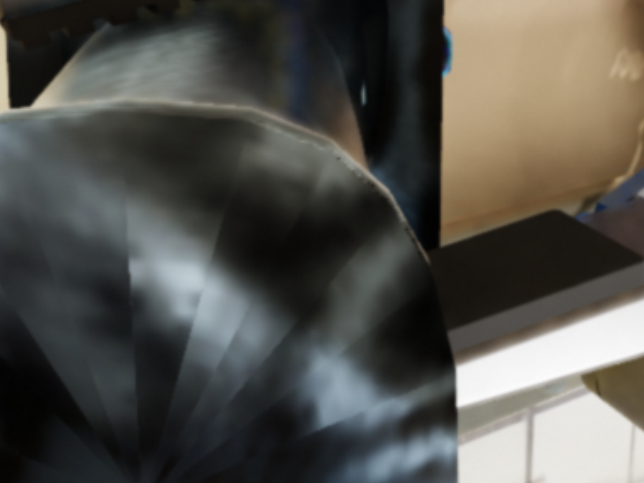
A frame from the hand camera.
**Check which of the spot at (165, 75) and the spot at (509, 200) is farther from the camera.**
the spot at (509, 200)

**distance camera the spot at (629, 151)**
roughly 608 mm

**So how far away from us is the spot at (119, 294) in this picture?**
roughly 73 mm

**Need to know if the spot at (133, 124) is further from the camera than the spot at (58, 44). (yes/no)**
no

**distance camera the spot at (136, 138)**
roughly 70 mm

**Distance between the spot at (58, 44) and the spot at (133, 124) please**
roughly 108 mm

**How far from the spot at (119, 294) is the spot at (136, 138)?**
roughly 9 mm

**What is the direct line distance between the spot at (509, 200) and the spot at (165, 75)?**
roughly 488 mm

